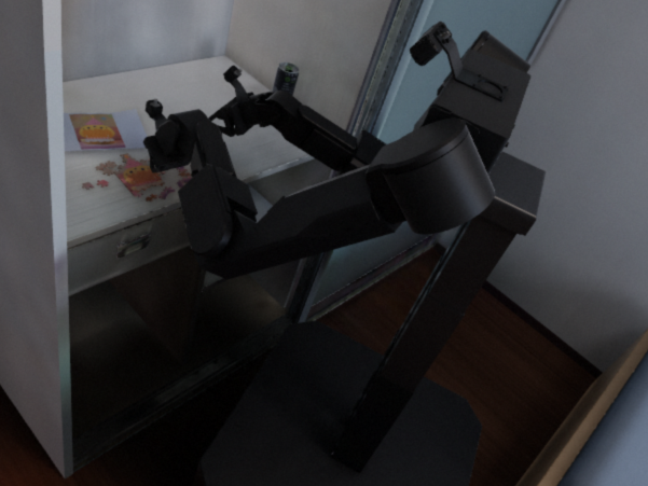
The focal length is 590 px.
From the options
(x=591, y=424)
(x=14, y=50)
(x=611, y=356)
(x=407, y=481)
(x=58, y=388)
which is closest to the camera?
(x=14, y=50)

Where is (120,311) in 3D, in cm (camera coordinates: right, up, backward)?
(-64.1, -21.7, -187.6)

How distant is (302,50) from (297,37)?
3.7cm

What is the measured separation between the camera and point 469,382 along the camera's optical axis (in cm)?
207.6

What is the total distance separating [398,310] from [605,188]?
0.84m

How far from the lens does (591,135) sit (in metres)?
1.97

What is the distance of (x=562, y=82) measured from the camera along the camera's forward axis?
1.98 meters

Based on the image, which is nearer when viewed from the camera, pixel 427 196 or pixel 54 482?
pixel 427 196

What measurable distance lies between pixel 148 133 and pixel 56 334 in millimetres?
545

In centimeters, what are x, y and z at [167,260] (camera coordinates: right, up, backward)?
(-42.7, -4.7, -162.7)

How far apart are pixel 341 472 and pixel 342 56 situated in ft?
3.38

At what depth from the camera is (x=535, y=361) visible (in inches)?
88.20

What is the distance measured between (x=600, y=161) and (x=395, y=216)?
148.5 centimetres

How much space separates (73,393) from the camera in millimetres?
1638

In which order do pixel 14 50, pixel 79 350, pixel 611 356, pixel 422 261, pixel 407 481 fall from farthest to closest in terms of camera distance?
pixel 422 261 → pixel 611 356 → pixel 79 350 → pixel 407 481 → pixel 14 50

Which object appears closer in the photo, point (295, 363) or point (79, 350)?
point (295, 363)

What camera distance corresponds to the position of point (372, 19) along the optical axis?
4.660 feet

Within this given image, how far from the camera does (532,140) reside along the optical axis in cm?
211.8

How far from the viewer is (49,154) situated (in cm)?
83.1

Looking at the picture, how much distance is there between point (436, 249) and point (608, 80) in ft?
3.19

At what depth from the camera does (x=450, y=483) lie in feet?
4.84

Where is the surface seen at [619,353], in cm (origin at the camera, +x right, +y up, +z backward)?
(109.1, -41.0, -217.9)

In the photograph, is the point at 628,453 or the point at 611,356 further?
the point at 611,356
